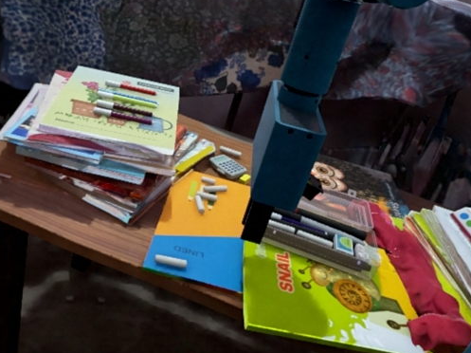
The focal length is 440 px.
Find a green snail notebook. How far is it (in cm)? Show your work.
Pixel: (378, 326)
Edge pixels: (243, 275), (413, 308)
Size in pixels = √((413 − 243)² + (308 − 275)²) = 173 px
Physical size ≈ 20.9 cm
Depth = focal length × physical size ÷ size in pixels = 440 × 20.9 ÷ 173 = 53.2 cm
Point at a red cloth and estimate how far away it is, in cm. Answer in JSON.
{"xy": [418, 270], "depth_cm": 57.5}
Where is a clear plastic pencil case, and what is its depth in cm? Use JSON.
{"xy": [318, 205], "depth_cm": 65.7}
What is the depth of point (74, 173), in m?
0.57
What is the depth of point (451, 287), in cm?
54.5
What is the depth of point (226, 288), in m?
0.49
